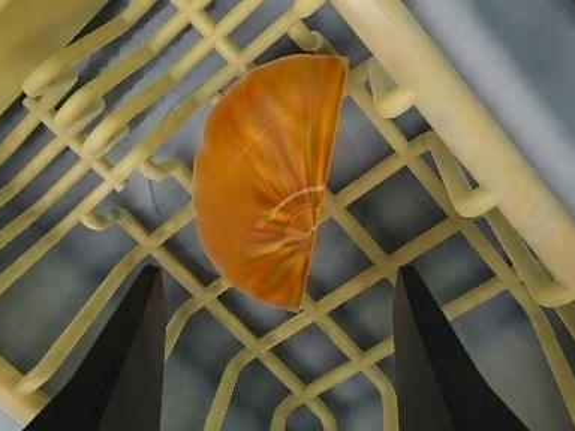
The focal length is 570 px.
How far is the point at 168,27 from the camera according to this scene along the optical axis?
0.446ft

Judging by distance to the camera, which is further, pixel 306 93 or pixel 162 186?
pixel 162 186

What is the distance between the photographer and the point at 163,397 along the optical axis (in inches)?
7.35

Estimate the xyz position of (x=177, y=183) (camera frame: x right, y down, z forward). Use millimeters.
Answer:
(-34, -10, 177)

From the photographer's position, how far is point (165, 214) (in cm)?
18.2

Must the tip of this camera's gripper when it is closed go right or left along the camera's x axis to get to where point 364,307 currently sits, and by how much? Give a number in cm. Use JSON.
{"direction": "right", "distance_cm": 2.7}

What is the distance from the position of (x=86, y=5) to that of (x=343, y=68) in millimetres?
59

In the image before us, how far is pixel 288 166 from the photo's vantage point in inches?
4.48

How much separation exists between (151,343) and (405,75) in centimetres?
6.2

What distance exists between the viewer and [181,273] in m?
0.182

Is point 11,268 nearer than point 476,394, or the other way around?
point 476,394

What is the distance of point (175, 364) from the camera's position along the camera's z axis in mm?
198

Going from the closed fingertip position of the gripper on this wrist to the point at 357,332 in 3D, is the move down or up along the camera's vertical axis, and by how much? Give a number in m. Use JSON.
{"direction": "down", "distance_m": 0.026}

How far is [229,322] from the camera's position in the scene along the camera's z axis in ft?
0.614

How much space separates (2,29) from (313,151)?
6.2cm

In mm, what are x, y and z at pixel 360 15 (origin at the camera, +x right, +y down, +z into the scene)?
(12, -32, 92)

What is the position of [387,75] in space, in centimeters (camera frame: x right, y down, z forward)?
(2.0, -2.9, 11.7)

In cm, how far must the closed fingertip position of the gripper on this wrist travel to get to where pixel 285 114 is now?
3.4

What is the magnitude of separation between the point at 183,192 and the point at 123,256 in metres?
0.032

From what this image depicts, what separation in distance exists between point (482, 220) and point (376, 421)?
7.6cm

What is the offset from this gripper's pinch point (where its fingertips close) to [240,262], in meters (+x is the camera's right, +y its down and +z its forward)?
(-0.009, -0.003, 0.019)

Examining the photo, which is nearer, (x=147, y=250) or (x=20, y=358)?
(x=20, y=358)

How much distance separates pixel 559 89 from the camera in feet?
0.489

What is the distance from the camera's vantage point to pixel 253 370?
0.204 metres

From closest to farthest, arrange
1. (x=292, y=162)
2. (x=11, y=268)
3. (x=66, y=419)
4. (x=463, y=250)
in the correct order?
(x=66, y=419) < (x=292, y=162) < (x=11, y=268) < (x=463, y=250)

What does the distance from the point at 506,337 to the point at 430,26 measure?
0.115 meters

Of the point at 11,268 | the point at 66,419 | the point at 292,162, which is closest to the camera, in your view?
the point at 66,419
